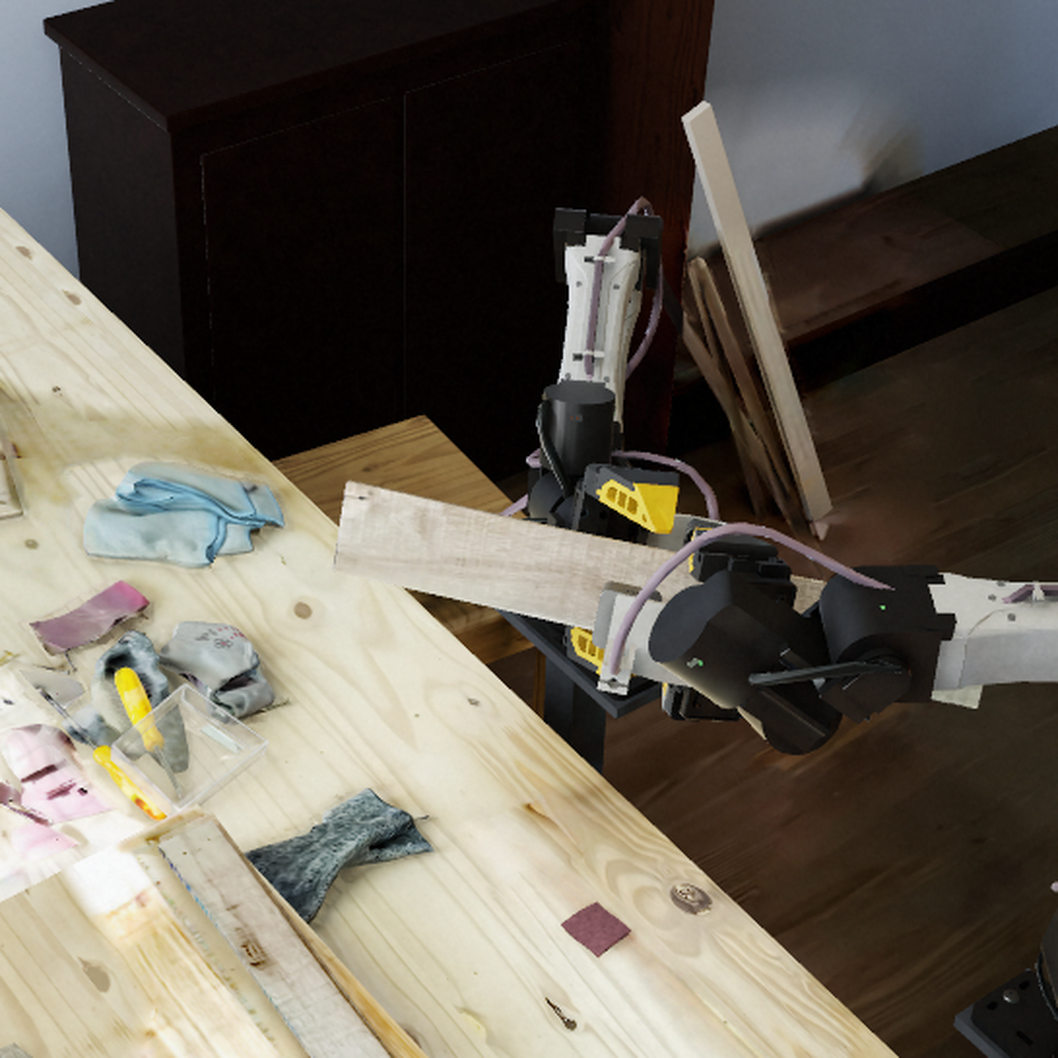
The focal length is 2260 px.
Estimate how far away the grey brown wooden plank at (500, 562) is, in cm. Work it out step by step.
True span ≈ 7.0 cm
Opposite edges: (491, 607), (511, 516)
Span in the image = √((511 − 491)² + (607 − 516)²) = 93 px
Depth = focal length × true span ÷ span in the image = 2260 × 7.0 ÷ 93 = 170.1 cm
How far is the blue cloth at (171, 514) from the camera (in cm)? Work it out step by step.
True span ≈ 17.1 cm
Opposite edges: (93, 503), (262, 527)
Span in the image = √((262 − 93)² + (527 − 503)²) = 171 px
Depth = focal length × true span ÷ span in the image = 2260 × 17.1 ÷ 171 = 226.0 cm
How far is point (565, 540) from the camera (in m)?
1.625
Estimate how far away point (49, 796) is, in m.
1.897
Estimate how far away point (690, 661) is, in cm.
140.3
